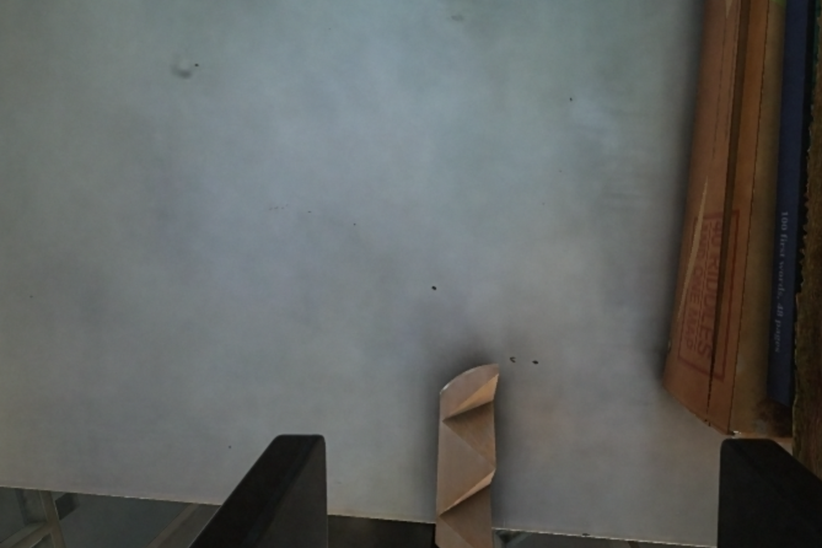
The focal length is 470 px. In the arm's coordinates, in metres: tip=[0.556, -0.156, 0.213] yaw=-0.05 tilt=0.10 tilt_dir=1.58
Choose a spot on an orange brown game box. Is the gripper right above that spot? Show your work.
Orange brown game box: at (705, 256)
Where the gripper would land: (492, 327)
Error right in the image ≈ 0.080 m
Error up in the image ≈ 0.031 m
Image right, in the arm's axes = (cos(yaw), sin(yaw)) = (cos(-0.05), sin(-0.05)) = (0.999, -0.050)
Image up, in the arm's axes = (-sin(yaw), cos(yaw)) = (0.050, 0.999)
Move = error right * image right + error up * image up = 0.080 * (0.999, -0.050) + 0.031 * (0.050, 0.999) = (0.081, 0.027) m
Goal = tip + move = (0.556, -0.156) + (0.081, 0.027) = (0.637, -0.129) m
Length of the move = sqrt(0.081^2 + 0.027^2) = 0.085 m
Lined up (within 0.02 m)? 0.085 >= 0.02, so no
